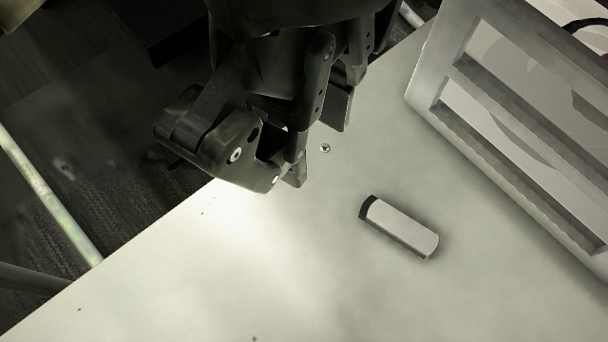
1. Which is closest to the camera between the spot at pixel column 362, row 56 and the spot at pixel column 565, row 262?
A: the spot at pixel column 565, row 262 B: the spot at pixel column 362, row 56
B: the spot at pixel column 362, row 56
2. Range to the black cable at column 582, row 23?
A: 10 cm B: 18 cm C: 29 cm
C: 29 cm
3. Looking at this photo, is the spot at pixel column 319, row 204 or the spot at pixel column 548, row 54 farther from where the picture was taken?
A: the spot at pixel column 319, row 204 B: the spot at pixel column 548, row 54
A: the spot at pixel column 319, row 204
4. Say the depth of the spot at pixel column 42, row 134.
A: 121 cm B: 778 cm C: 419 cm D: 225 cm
A: 121 cm
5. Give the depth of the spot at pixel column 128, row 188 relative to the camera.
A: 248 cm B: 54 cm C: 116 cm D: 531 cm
C: 116 cm
